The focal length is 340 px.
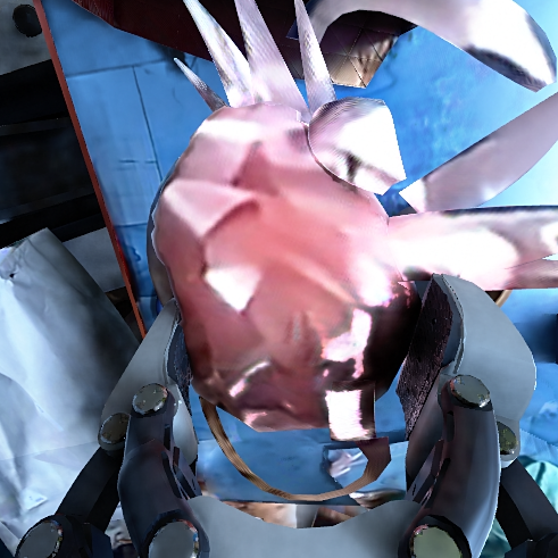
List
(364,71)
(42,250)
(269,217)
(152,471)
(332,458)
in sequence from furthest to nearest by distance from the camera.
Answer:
(42,250) > (332,458) > (364,71) > (269,217) > (152,471)

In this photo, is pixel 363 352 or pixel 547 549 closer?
pixel 547 549

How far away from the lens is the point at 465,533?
0.05 m

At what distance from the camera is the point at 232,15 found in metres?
0.21

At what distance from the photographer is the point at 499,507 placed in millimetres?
80

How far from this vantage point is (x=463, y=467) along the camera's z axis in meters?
0.06

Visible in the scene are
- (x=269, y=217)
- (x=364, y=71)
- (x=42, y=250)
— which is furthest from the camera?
(x=42, y=250)

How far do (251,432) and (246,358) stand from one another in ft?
0.86

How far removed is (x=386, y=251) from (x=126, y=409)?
83mm

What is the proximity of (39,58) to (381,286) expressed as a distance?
0.81m

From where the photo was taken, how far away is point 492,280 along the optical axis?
0.10m

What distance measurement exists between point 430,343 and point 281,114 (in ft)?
0.25

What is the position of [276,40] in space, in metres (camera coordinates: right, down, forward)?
(-0.001, -0.150, 0.215)

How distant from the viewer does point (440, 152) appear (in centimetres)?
24.0

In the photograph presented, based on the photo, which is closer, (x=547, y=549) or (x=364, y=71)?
(x=547, y=549)

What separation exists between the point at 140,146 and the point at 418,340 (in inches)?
8.95

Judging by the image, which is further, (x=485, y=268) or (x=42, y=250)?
(x=42, y=250)

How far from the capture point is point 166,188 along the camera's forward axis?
0.307ft

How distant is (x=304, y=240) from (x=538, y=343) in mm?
302

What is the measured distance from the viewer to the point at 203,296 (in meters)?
0.10

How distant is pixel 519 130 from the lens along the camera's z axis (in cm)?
10.5

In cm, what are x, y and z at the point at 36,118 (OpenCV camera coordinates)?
(-58.7, -38.9, 83.6)

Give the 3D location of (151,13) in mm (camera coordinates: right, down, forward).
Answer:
(-79, -165, 213)
